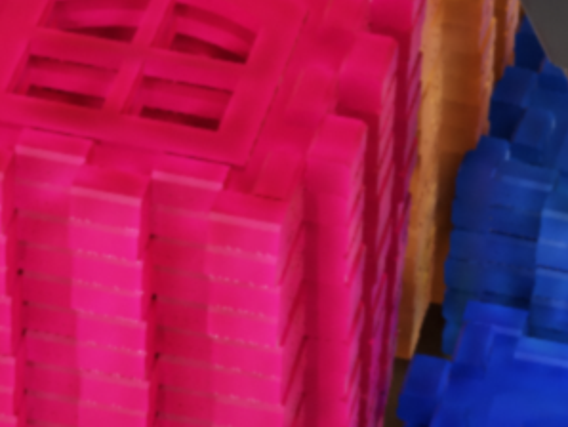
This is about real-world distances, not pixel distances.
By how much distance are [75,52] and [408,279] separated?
90 millimetres

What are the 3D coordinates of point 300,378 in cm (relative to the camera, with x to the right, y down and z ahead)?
(0.2, 1.8, 48.6)

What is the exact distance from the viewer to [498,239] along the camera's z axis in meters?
0.563

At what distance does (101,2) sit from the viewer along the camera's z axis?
49.7 centimetres

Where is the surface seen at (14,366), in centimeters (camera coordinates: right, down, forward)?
(-2.8, 1.6, 48.2)

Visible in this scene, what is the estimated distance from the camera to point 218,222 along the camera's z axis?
461mm

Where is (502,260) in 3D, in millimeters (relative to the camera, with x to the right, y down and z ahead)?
(27, 6, 565)

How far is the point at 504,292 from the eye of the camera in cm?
56.8

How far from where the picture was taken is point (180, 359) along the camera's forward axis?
19.00 inches

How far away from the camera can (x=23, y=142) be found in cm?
46.9

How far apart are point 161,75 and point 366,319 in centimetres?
3.9

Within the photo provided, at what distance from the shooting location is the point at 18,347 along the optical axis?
483 millimetres

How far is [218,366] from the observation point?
0.476 metres

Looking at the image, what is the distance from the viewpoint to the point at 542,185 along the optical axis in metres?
0.557

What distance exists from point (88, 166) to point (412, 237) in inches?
3.87

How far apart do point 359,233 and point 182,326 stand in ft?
0.070
